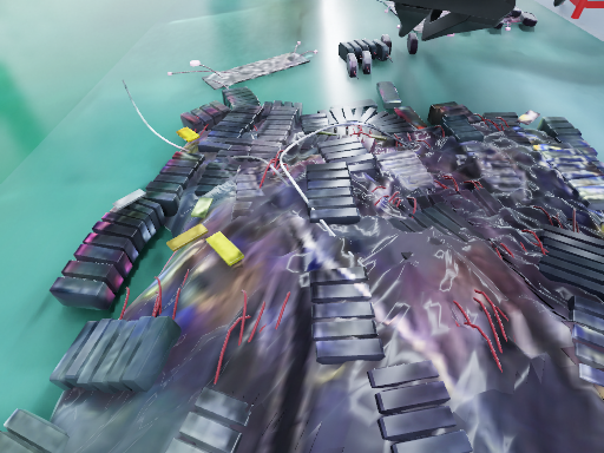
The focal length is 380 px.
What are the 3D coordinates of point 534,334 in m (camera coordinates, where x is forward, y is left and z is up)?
(0.087, -0.054, -0.025)

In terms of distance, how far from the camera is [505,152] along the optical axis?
0.513ft

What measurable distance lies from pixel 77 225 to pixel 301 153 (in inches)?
3.89

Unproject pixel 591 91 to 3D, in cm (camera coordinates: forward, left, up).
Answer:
(22.3, -17.2, 8.0)

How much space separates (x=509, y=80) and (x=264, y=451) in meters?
0.26

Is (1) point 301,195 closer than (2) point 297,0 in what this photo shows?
Yes

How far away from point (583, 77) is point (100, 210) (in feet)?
0.95

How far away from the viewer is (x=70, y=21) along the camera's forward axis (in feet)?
1.28

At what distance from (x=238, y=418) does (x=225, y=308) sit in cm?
2.9

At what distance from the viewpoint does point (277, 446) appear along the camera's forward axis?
72 millimetres

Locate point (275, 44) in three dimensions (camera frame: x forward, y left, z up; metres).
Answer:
(0.308, 0.022, 0.149)

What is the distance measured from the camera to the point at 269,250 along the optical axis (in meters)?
0.11

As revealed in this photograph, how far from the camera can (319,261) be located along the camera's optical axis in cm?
10.2

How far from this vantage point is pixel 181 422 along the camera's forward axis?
8.0 cm

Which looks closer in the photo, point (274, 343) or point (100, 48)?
point (274, 343)

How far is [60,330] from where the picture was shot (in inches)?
4.78

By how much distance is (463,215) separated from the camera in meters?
0.12

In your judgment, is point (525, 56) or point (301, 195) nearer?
point (301, 195)

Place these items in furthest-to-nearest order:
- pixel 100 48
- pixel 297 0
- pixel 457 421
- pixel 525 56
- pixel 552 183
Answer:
pixel 297 0 > pixel 100 48 > pixel 525 56 > pixel 552 183 > pixel 457 421

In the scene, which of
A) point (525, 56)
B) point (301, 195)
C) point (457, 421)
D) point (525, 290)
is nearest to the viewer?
point (457, 421)

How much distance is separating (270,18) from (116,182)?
0.860 ft

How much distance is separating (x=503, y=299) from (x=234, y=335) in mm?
67

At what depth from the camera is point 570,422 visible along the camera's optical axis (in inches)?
2.88
